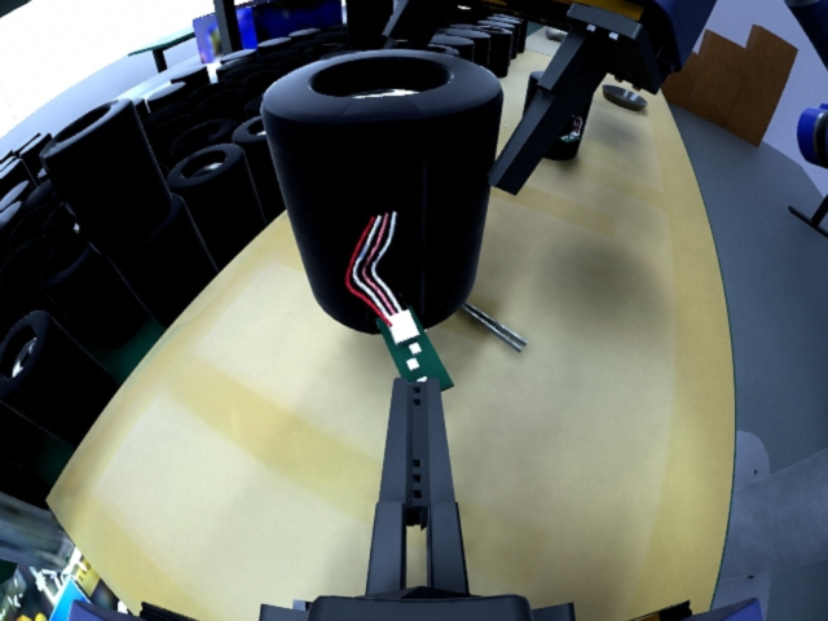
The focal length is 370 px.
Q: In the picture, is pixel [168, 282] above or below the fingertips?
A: In the picture, pixel [168, 282] is above the fingertips.
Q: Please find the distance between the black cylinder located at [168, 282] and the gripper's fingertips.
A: Around 10.9 inches, I'd say.
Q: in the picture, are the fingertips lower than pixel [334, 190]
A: Yes.
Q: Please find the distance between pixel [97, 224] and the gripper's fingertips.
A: Around 10.9 inches, I'd say.
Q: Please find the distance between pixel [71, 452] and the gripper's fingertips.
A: Around 14.5 inches, I'd say.
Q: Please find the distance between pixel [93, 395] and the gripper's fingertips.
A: Around 12.1 inches, I'd say.
